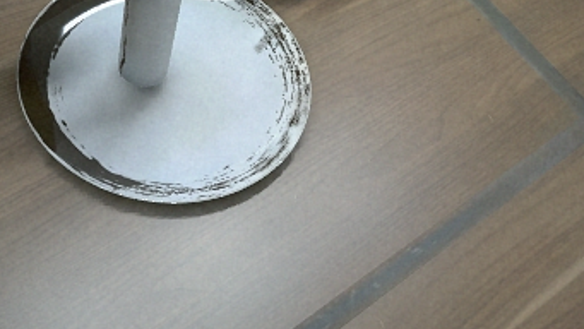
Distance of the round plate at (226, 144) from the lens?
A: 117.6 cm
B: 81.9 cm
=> B
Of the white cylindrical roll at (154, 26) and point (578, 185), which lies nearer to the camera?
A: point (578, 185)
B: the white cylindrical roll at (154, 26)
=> B
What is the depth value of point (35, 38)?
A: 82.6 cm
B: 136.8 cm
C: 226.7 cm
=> A
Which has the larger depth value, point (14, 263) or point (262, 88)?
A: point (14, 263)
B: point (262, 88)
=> B
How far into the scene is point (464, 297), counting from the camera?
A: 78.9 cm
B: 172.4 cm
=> A
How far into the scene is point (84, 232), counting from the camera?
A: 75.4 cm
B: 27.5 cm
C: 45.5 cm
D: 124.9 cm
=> A
